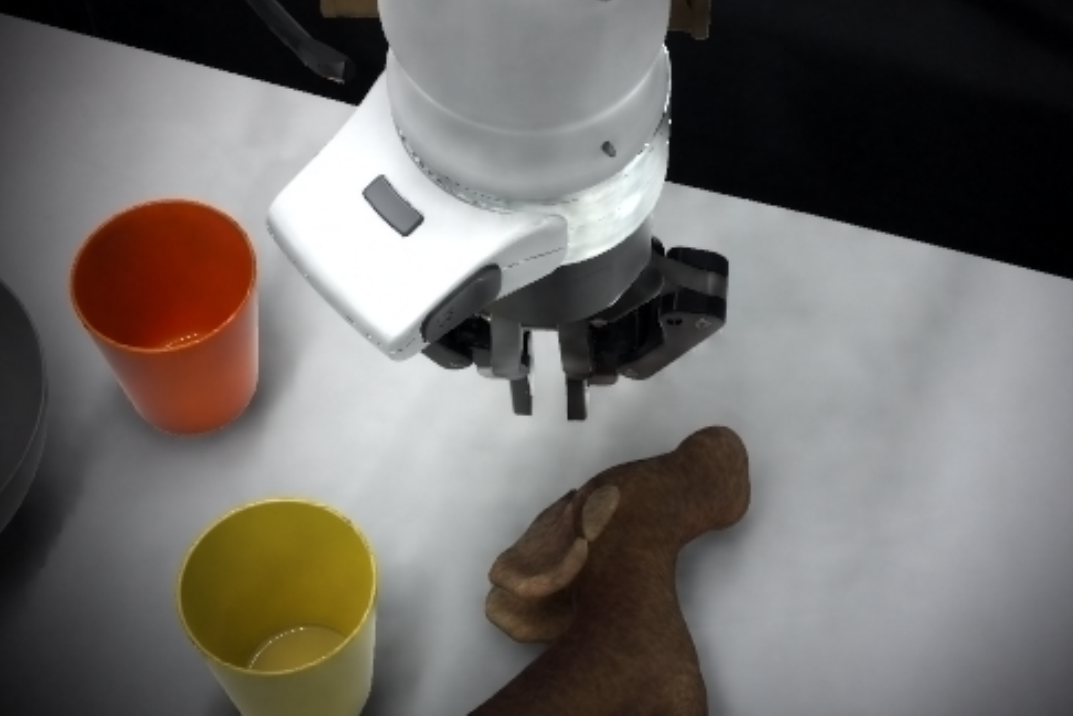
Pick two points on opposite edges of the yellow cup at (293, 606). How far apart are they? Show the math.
Real size ≈ 7.6 cm
Endpoints: (176, 606), (374, 606)
Apparent size = 374 − 176 = 198 px
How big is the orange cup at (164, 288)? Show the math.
Real size ≈ 10.0 cm
Endpoints: (164, 198), (164, 430)
Apparent size = 430 − 198 = 232 px
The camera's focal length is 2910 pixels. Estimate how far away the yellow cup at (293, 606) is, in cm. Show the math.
Distance = focal length × real size / apparent size = 2910 × 7.6 / 198 = 111.7 cm
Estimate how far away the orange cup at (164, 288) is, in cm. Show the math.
Distance = focal length × real size / apparent size = 2910 × 10.0 / 232 = 125.4 cm
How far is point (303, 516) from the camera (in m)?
1.136
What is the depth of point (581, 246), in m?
0.915
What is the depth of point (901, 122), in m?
1.336
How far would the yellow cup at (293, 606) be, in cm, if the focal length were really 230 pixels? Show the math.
Distance = focal length × real size / apparent size = 230 × 7.6 / 198 = 8.8 cm
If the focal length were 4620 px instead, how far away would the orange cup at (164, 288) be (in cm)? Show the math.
Distance = focal length × real size / apparent size = 4620 × 10.0 / 232 = 199.1 cm
